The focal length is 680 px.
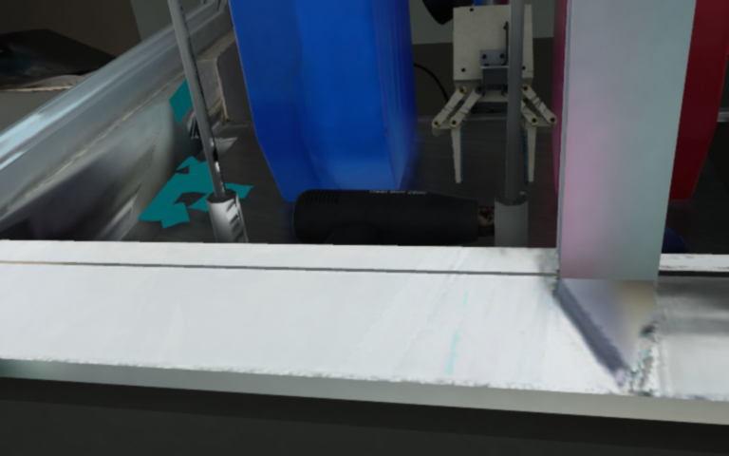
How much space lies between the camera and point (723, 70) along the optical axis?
0.692m

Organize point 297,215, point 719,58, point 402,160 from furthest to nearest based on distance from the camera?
point 402,160
point 297,215
point 719,58

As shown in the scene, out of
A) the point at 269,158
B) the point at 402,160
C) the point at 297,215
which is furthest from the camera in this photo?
the point at 402,160

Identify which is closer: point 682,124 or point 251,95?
point 682,124

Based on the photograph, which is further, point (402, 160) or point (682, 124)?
point (402, 160)

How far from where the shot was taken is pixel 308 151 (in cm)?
83.5

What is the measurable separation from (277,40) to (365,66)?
0.338 feet

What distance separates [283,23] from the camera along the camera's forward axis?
2.454 ft

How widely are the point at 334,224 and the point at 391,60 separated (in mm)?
229

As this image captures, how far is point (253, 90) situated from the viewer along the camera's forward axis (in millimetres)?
797

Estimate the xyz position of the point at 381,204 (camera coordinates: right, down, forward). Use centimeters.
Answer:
(1.9, -2.6, 76.8)

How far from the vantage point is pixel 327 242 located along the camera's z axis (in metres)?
0.748

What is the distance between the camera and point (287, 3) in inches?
28.96

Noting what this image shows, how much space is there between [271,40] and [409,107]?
0.300m

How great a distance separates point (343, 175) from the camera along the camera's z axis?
0.865 metres

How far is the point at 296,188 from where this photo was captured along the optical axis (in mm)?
900

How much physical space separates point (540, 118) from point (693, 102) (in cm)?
16.5

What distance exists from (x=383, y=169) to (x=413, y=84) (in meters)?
0.252

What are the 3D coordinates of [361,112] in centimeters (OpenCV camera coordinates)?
(-0.4, -13.4, 78.7)

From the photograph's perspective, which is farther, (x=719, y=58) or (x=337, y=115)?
(x=337, y=115)

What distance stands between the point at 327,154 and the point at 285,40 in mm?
148

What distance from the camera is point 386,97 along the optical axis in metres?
0.818

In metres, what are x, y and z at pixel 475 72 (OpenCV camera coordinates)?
(0.115, -0.161, 0.704)
